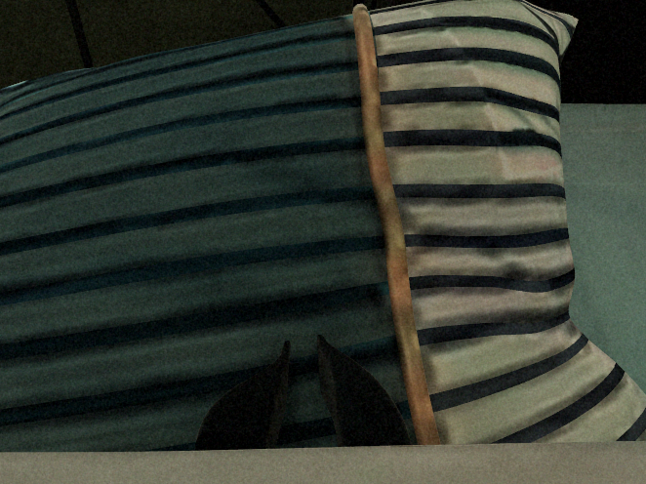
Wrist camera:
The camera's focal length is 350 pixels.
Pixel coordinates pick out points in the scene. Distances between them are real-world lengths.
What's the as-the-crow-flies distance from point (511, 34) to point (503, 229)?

It comes to 11.8cm.

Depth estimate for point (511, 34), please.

Its depth is about 21.3cm.

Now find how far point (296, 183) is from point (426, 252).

I'd say 7.4cm.

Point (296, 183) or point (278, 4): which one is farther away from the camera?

Point (278, 4), I'd say.

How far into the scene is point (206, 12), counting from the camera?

Looks like 98.4cm.

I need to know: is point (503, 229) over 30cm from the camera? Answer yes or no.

No

